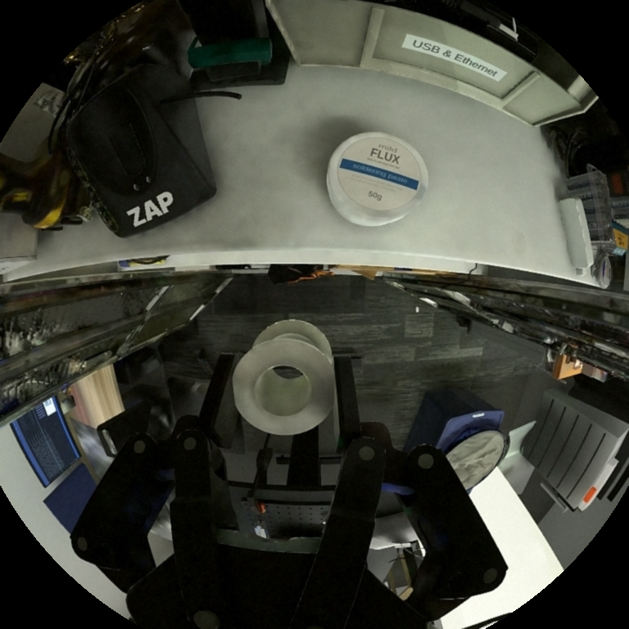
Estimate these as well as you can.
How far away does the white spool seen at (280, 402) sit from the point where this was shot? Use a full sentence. Relative to the camera, the white spool seen at (280, 402) sits at a depth of 10.4 centimetres.
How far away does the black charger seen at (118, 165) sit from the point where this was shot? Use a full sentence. Relative to the camera, the black charger seen at (118, 165) sits at a depth of 10.6 centimetres.
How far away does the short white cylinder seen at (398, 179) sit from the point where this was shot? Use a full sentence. Relative to the camera, the short white cylinder seen at (398, 179) sits at a depth of 11.7 centimetres.
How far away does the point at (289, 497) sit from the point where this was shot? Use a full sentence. Relative to the camera, the point at (289, 497) sits at a depth of 45.0 centimetres.
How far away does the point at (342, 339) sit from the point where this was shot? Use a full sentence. Relative to the camera, the point at (342, 339) sits at a depth of 158.3 centimetres.
